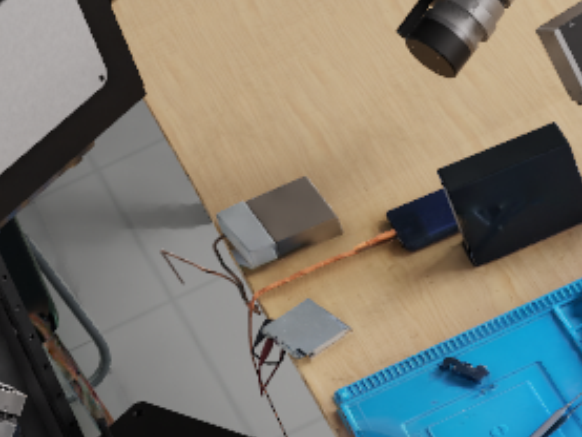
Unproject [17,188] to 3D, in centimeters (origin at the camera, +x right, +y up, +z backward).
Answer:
(-25.5, 2.9, -338.9)

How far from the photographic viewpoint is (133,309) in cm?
491.9

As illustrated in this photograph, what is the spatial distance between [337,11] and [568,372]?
0.769 metres

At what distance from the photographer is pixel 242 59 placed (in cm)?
386.9

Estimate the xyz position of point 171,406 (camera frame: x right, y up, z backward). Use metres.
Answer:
(-0.156, -0.244, -4.710)

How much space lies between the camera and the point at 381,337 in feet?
11.092

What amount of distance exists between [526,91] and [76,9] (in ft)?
1.662

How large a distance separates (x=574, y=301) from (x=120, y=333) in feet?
5.386

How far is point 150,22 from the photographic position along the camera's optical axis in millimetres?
3999

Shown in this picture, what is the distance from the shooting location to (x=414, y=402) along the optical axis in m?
3.277

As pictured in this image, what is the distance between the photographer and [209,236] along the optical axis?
5004mm

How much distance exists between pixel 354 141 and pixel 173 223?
141.3 centimetres

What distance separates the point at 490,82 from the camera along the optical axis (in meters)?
3.672

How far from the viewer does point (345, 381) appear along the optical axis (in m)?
3.344
